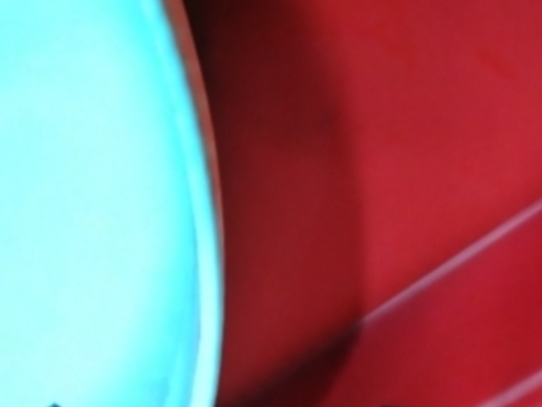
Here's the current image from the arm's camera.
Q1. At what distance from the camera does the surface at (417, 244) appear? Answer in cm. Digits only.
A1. 12.5

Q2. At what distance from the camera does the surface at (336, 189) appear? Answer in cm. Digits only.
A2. 12.5

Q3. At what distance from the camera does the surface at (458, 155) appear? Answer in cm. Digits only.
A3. 11.8

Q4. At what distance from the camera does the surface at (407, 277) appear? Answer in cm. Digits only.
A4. 12.8

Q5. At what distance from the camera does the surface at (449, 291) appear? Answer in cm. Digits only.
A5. 12.4

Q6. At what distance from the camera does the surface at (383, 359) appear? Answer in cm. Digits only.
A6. 12.8

